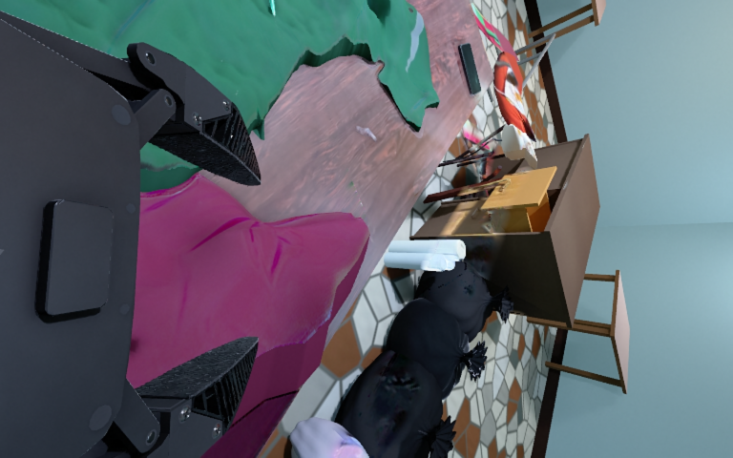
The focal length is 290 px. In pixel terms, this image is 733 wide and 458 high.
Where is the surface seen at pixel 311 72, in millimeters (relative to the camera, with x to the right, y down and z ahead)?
(-95, -269, 496)

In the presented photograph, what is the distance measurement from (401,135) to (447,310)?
1087 mm

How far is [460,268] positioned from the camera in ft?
5.13

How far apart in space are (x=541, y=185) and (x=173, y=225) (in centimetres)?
145.2

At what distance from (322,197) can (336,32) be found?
28.6 cm

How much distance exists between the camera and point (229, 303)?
333mm

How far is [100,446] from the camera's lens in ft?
0.27

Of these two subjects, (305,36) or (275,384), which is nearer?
(275,384)

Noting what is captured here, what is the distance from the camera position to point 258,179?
0.568ft

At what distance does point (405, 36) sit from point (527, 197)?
0.94 m

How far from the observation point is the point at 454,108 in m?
0.83

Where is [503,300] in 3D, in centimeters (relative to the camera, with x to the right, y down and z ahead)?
(73.6, 38.2, 154.4)

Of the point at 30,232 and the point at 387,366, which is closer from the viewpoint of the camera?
the point at 30,232

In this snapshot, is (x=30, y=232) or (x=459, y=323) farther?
(x=459, y=323)

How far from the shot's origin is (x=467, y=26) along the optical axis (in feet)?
2.98

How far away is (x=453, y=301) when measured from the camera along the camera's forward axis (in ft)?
4.84

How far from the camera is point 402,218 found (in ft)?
2.13
